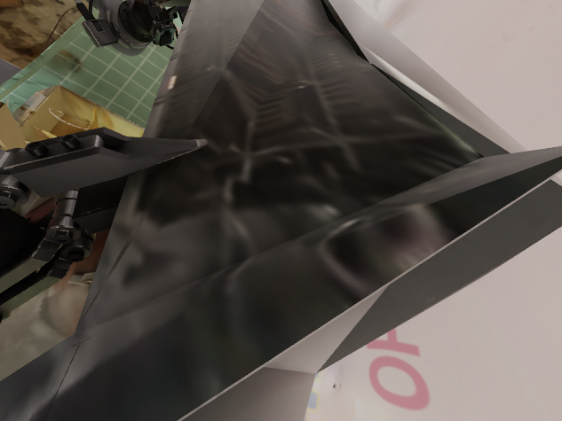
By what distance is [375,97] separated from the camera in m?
0.116

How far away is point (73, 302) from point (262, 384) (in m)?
0.275

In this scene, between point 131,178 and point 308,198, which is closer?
point 308,198

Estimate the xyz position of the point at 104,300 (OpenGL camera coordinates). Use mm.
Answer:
(-52, -27, -70)

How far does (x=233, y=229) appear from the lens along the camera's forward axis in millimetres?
78

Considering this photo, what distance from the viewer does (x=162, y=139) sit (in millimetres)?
103

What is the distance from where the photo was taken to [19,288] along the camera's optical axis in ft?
0.346

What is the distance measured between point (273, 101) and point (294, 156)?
0.184ft

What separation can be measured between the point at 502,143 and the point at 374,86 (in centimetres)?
14.2

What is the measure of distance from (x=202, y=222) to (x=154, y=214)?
0.065ft

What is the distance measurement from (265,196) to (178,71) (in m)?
0.135

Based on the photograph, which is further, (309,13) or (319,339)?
(309,13)

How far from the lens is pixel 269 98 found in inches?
5.41

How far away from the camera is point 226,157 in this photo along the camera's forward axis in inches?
4.16

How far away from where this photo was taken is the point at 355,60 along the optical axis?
14.7cm

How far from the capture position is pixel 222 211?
8.3 cm

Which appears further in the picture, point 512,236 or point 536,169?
point 512,236

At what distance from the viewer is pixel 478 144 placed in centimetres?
15.7

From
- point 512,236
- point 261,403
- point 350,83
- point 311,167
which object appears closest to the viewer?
point 311,167

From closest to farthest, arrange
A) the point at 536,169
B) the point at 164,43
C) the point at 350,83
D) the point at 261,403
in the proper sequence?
1. the point at 536,169
2. the point at 350,83
3. the point at 261,403
4. the point at 164,43

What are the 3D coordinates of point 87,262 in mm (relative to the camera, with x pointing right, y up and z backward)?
(-254, -71, -314)

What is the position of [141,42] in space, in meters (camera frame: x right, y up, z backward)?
(-0.300, 0.367, -0.529)
